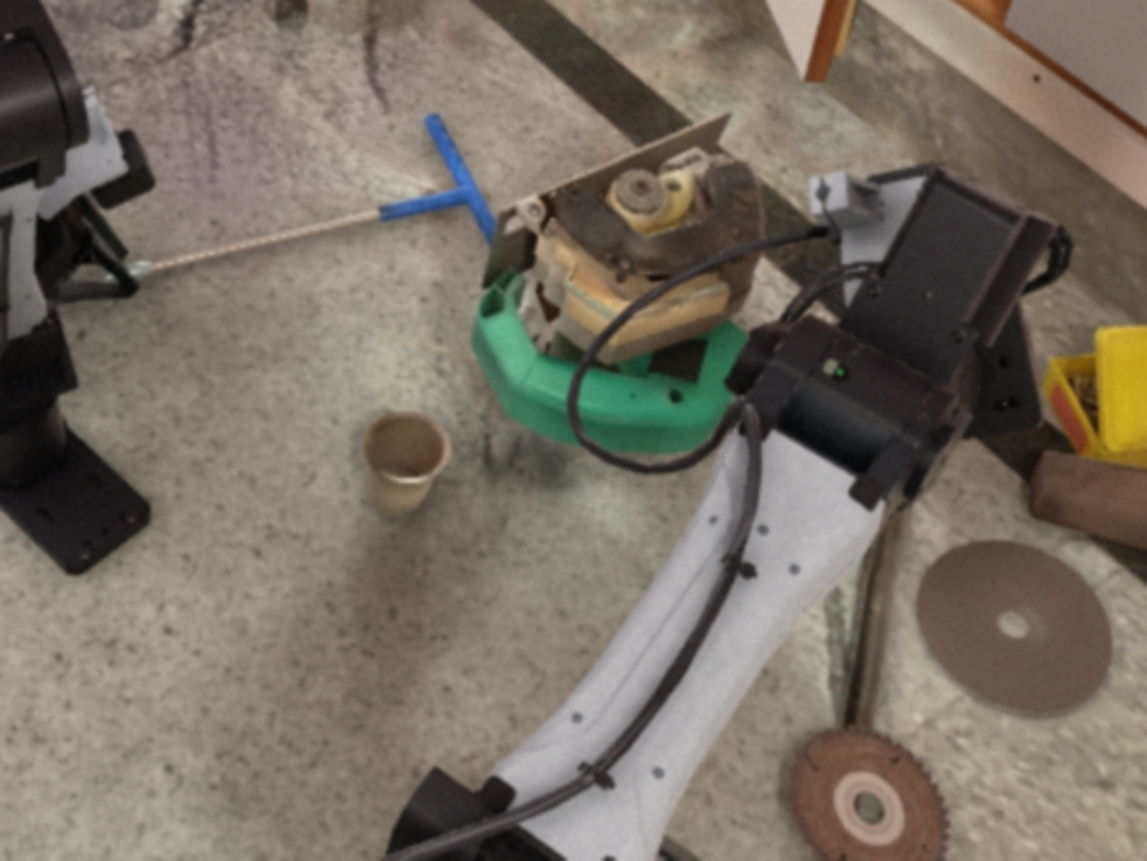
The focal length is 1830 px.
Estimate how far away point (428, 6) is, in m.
1.546
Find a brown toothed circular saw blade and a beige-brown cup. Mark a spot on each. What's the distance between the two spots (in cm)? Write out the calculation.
Brown toothed circular saw blade: pixel (835, 755), depth ≈ 109.2 cm
Beige-brown cup: pixel (401, 471), depth ≈ 122.8 cm
Offset across the image ≈ 30.2 cm
Depth offset = 122.8 - 109.2 = 13.6 cm
Straight-line distance = sqrt(offset across the image^2 + depth offset^2) = sqrt(30.2^2 + 13.6^2) = 33.1 cm
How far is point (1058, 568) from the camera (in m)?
1.202
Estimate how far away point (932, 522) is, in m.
1.227
